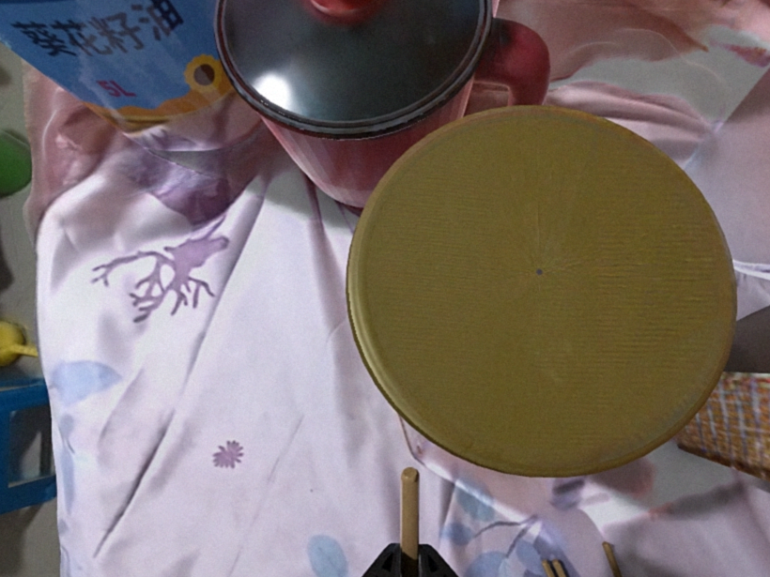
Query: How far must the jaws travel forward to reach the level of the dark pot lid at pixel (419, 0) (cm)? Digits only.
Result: 15.8
